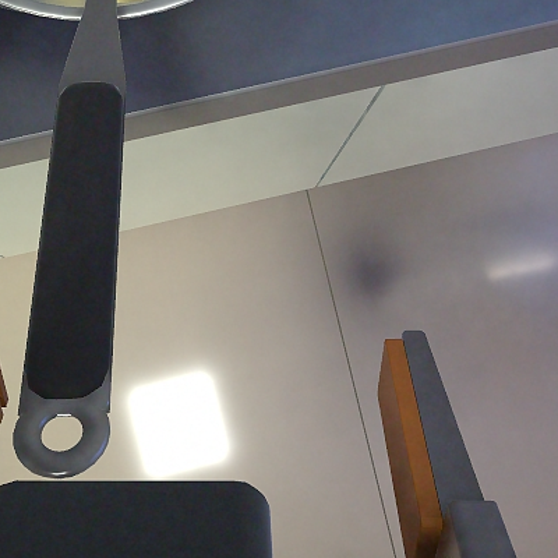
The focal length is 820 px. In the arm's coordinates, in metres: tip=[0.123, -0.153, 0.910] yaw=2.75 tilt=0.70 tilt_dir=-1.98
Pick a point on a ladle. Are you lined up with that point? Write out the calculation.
Ladle: at (87, 169)
Going straight down, the gripper lands at: (230, 314)
Error right in the image ≈ -0.033 m
Error up in the image ≈ 0.048 m
Image right, in the arm's axes = (cos(yaw), sin(yaw)) = (cos(2.75), sin(2.75)) = (-0.924, 0.382)
Image up, in the arm's axes = (-sin(yaw), cos(yaw)) = (-0.382, -0.924)
Move = error right · image right + error up · image up = -0.033 · (-0.924, 0.382) + 0.048 · (-0.382, -0.924) = (0.012, -0.057) m
Target = tip + move = (0.123, -0.153) + (0.012, -0.057) = (0.135, -0.210) m
Distance to move = √(0.012² + (-0.057)²) = 0.058 m
Lined up (within 0.02 m)? 0.058 ≥ 0.02, so no
